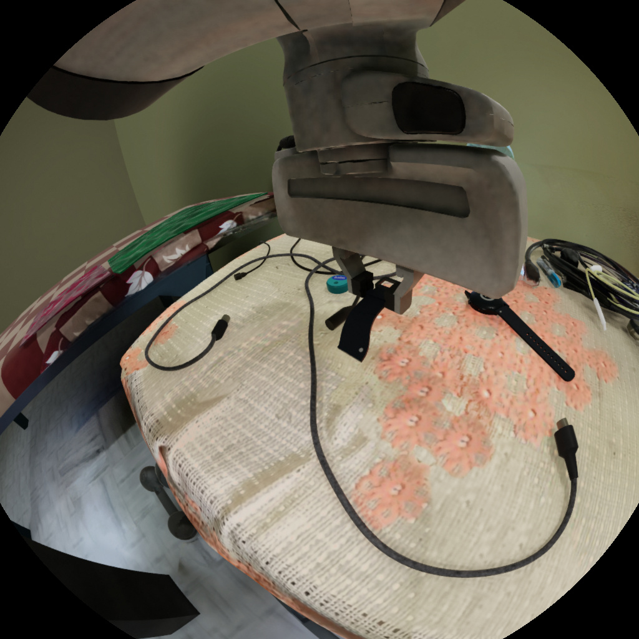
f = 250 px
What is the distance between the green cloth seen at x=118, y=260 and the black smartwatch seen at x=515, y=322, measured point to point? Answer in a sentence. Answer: The distance of the green cloth seen at x=118, y=260 from the black smartwatch seen at x=515, y=322 is about 93.0 cm.
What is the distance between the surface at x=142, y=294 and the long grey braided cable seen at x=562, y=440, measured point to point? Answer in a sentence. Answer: The distance of the surface at x=142, y=294 from the long grey braided cable seen at x=562, y=440 is about 82.4 cm.
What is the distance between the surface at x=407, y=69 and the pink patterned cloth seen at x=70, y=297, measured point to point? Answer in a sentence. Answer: The distance of the surface at x=407, y=69 from the pink patterned cloth seen at x=70, y=297 is about 81.1 cm.
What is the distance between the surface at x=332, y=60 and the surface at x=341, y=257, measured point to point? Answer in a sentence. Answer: The distance of the surface at x=332, y=60 from the surface at x=341, y=257 is about 14.2 cm.
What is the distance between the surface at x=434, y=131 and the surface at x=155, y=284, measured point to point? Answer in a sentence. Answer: The distance of the surface at x=434, y=131 from the surface at x=155, y=284 is about 72.4 cm.
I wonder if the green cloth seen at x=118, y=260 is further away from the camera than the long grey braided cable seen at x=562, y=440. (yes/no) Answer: Yes
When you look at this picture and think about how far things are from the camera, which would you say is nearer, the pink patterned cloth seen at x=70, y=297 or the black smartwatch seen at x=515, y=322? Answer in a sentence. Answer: Of the pink patterned cloth seen at x=70, y=297 and the black smartwatch seen at x=515, y=322, the shallower in depth is the black smartwatch.
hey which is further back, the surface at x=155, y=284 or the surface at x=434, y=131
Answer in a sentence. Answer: As for the surface at x=155, y=284 and the surface at x=434, y=131, the farther away is the surface at x=155, y=284.
